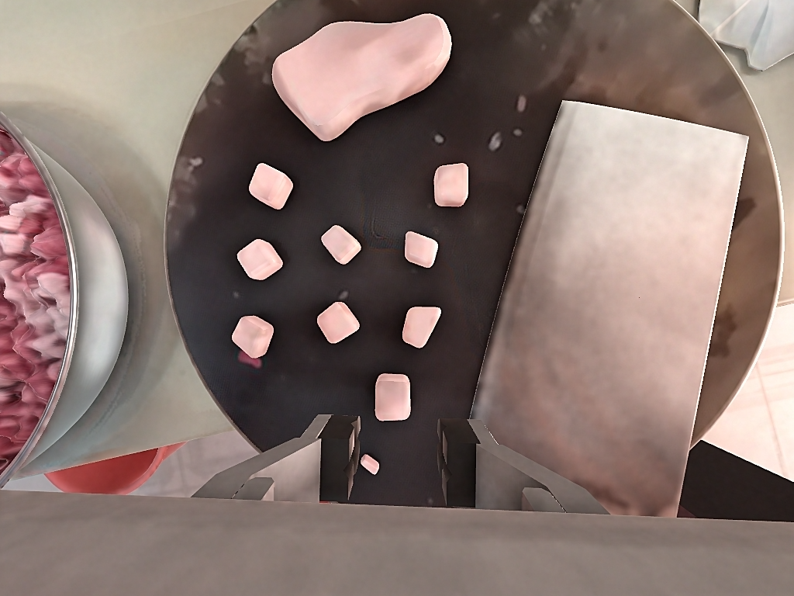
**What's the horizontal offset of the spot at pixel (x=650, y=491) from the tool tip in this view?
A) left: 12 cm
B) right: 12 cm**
B

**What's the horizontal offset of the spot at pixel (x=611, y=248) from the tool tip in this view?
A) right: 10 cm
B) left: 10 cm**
A

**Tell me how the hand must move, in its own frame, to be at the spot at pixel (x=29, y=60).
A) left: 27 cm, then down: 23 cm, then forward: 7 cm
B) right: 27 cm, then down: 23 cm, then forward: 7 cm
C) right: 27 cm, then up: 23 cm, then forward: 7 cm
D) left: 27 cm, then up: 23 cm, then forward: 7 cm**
D

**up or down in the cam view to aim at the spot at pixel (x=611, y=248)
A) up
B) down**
A

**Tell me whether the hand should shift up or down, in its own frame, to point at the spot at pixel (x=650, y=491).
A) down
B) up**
A

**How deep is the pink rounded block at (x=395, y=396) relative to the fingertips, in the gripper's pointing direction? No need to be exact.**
2 cm

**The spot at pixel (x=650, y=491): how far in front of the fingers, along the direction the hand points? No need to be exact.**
3 cm

